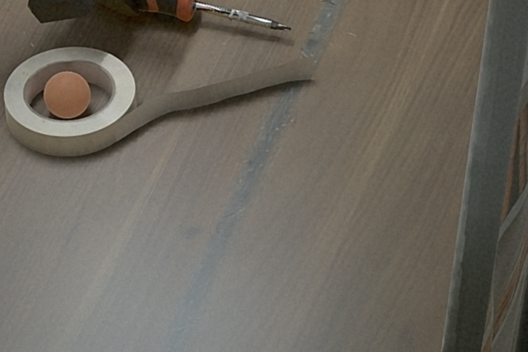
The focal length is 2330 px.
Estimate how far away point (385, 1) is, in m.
2.158
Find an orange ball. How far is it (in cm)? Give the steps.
Position in the image: (63, 90)
Edge pixels: (43, 95), (90, 95)
Span in pixels = 90 − 43 = 47 px
Real span ≈ 4.1 cm
Distance = focal length × real span ÷ span in pixels = 2330 × 4.1 ÷ 47 = 203.3 cm
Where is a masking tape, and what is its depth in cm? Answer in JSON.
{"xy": [17, 115], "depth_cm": 202.0}
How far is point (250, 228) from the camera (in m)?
1.944
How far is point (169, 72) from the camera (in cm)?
209.3
